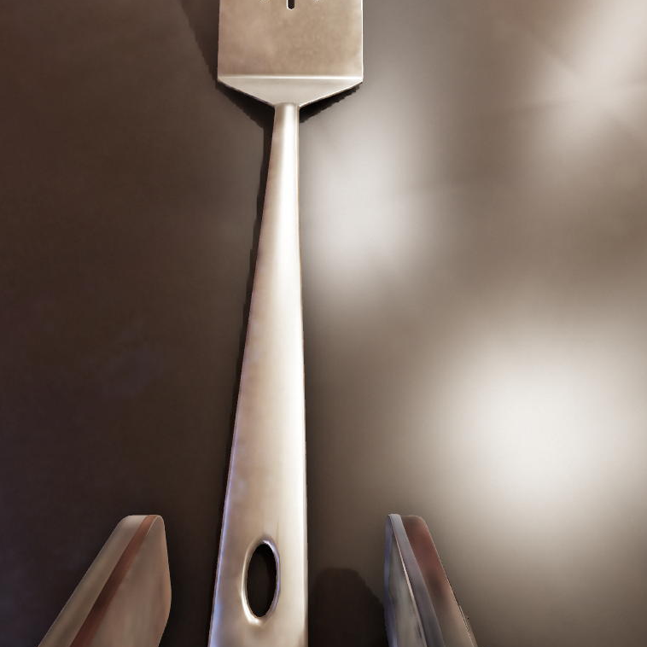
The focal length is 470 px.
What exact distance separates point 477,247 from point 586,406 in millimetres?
54

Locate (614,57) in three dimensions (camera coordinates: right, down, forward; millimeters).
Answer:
(119, -109, 198)

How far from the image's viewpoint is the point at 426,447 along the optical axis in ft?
0.35

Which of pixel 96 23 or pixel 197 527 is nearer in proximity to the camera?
pixel 197 527

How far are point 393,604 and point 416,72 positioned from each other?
0.19 meters

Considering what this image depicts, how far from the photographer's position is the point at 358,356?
12.1cm

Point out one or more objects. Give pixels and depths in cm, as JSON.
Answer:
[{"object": "steel slotted spatula", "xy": [265, 428], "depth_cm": 10.4}]

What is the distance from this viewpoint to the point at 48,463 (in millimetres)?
104

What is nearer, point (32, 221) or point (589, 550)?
point (589, 550)

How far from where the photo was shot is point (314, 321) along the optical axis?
126 millimetres

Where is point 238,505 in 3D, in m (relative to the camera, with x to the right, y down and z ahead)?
(-0.018, 0.038, 0.096)

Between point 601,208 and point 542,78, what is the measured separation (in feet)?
0.23

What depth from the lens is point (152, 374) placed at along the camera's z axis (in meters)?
0.12

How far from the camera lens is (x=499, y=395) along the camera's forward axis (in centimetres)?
11.6

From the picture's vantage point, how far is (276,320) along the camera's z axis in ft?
0.39

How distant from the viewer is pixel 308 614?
0.09 meters

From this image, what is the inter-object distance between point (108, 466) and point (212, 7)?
0.21 m
